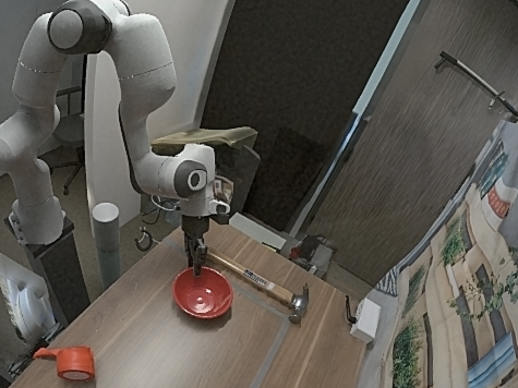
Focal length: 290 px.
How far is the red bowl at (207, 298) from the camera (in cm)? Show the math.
True size ≈ 16.4 cm
Opposite edges: (172, 292), (233, 292)
Size in pixels = 233 - 172 = 61 px
Distance = focal length * true size / size in pixels = 290 * 16.4 / 61 = 78.0 cm
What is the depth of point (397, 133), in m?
1.681
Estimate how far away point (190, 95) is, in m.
1.842
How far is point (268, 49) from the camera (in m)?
1.668
